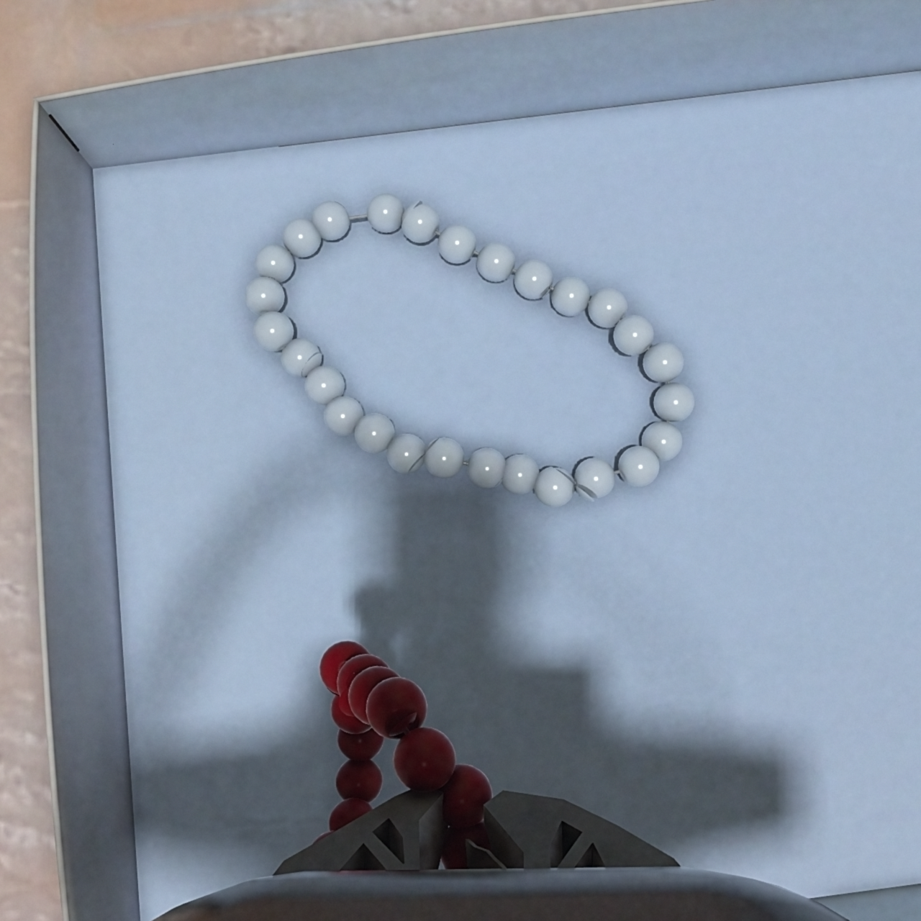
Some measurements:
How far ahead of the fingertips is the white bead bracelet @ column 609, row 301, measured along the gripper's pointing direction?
The white bead bracelet @ column 609, row 301: 121 mm.
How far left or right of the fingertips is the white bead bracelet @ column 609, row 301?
From here, 36 mm right.
